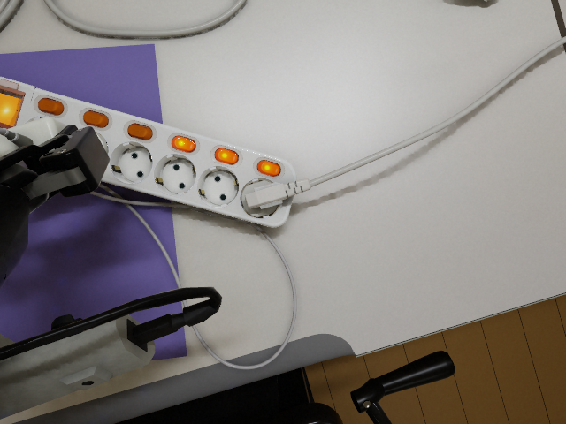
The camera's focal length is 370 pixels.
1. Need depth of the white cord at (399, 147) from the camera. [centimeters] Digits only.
33.5
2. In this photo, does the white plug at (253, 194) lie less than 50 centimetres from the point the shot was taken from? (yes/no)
yes
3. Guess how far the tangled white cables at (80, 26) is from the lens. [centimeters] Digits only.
38.6
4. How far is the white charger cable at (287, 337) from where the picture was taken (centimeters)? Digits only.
39.6
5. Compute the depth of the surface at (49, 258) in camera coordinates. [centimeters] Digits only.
38.8
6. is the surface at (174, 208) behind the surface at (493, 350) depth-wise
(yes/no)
no
